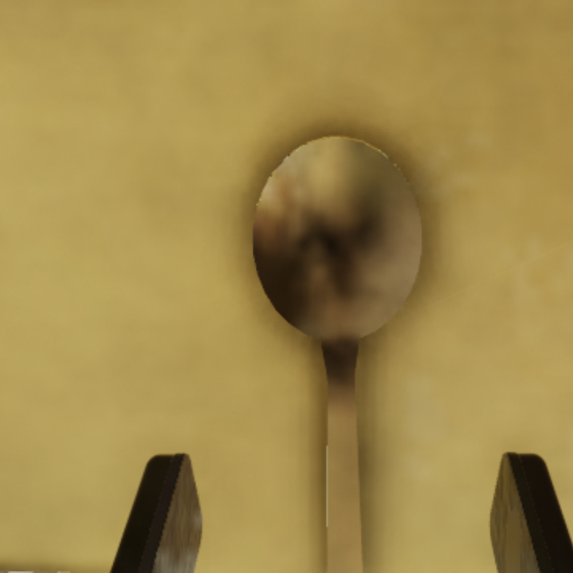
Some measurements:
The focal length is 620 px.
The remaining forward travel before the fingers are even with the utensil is 3.8 cm.
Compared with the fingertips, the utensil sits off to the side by 0.5 cm to the right.
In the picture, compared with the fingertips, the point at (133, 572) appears lower.
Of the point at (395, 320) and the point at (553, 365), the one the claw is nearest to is the point at (395, 320).
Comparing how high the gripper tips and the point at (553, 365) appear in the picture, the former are lower.
